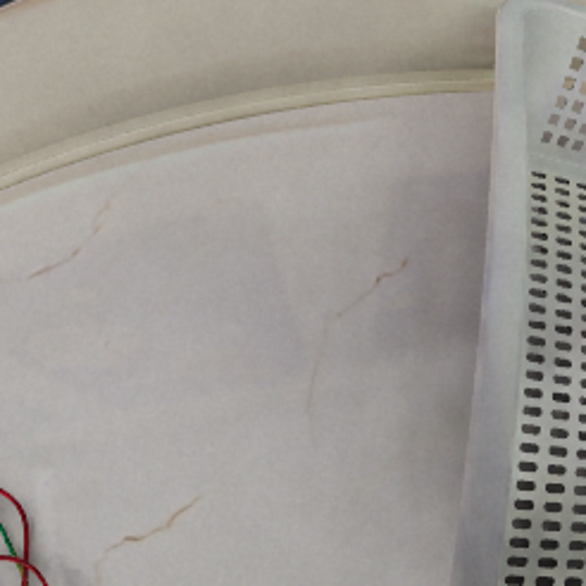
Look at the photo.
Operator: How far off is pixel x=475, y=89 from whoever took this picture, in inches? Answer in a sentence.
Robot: The distance from the camera to pixel x=475, y=89 is 12.6in.
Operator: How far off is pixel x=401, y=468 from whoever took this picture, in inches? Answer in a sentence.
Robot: The distance from the camera to pixel x=401, y=468 is 8.5in.
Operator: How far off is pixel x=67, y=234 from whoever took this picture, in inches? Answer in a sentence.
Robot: The distance from the camera to pixel x=67, y=234 is 11.6in.
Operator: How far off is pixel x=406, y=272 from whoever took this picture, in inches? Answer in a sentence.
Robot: The distance from the camera to pixel x=406, y=272 is 10.1in.
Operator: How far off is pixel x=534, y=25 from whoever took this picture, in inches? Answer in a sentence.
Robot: The distance from the camera to pixel x=534, y=25 is 8.2in.
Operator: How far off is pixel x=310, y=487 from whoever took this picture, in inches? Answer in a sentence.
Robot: The distance from the camera to pixel x=310, y=487 is 8.5in.
